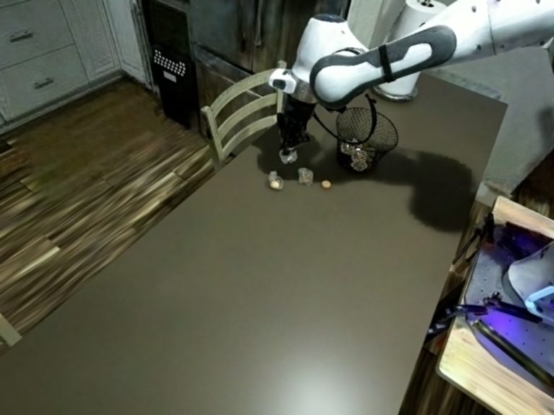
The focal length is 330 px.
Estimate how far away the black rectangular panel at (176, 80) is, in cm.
226.3
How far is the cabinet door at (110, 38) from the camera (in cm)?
226.7
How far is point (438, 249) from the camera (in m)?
0.830
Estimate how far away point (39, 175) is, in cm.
203.8
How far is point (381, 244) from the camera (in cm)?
82.4
